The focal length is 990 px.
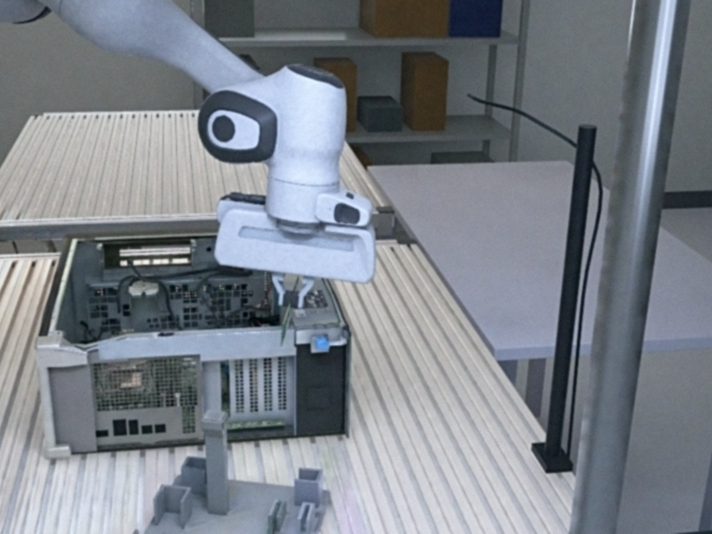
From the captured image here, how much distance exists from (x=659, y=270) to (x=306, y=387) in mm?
1007

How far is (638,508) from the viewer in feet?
8.825

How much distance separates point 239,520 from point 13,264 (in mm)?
1043

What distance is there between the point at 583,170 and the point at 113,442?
72.8 cm

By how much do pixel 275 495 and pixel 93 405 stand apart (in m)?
0.281

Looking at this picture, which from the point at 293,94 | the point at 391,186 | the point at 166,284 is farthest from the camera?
the point at 391,186

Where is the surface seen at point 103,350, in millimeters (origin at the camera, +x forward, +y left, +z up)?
(1310, 335, -112)

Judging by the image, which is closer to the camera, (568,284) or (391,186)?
(568,284)

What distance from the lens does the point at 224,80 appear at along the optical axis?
1291 mm

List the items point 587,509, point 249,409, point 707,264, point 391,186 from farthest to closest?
point 391,186 → point 707,264 → point 249,409 → point 587,509

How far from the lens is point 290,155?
116.3 centimetres

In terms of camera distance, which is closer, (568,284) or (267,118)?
(267,118)

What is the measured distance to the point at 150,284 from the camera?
5.470ft

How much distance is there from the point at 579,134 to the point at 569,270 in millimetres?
176

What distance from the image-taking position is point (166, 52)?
50.27 inches

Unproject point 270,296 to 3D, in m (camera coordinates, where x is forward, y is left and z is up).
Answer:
(1.680, 0.145, -0.050)

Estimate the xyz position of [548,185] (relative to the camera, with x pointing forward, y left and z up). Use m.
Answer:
(2.664, -0.517, 0.218)

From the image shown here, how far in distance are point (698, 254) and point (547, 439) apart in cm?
99.1

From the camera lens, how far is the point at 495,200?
252.6 cm

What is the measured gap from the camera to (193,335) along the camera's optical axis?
132.6 cm

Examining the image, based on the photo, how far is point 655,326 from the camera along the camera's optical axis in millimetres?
1819

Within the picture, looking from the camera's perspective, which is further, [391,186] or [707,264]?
[391,186]

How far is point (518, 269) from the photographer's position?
2072mm
